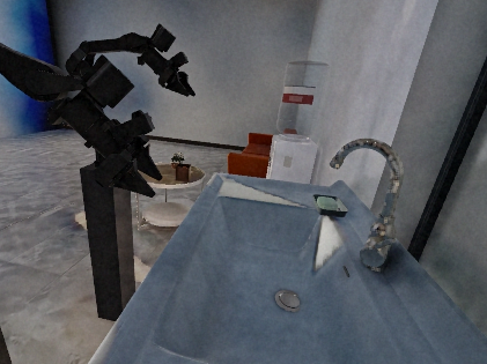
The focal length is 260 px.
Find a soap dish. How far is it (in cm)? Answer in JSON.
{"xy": [327, 212], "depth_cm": 78.3}
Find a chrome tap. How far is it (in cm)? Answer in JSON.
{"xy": [383, 232], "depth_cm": 52.5}
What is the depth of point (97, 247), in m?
1.159
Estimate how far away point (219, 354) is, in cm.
47.6
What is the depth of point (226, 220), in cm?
86.6
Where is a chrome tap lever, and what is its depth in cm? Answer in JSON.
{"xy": [377, 253], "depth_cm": 49.1}
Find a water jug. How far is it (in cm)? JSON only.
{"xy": [307, 110], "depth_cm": 163.7}
